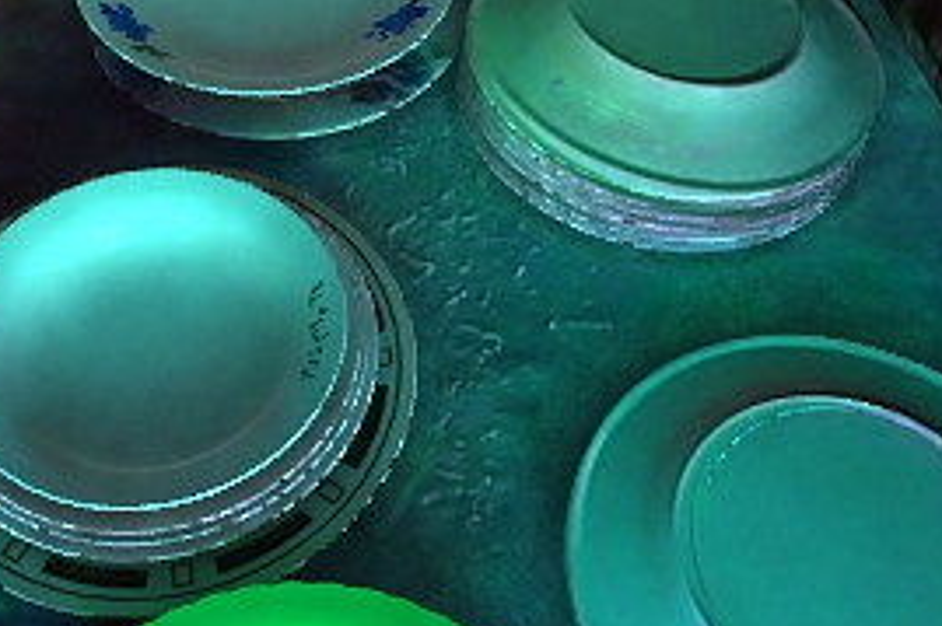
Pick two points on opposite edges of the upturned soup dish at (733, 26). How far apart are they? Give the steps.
Physical span: about 24.1 cm
Opposite edges: (470, 57), (882, 57)
Span in pixels = 882 - 470 = 412 px
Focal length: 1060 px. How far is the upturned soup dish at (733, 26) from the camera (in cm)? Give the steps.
Depth = focal length * physical span / span in pixels = 1060 * 24.1 / 412 = 62.0 cm
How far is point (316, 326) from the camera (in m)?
0.495
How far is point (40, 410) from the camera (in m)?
0.494
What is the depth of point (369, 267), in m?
0.552
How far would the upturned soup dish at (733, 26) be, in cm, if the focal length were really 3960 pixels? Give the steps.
Depth = focal length * physical span / span in pixels = 3960 * 24.1 / 412 = 231.6 cm
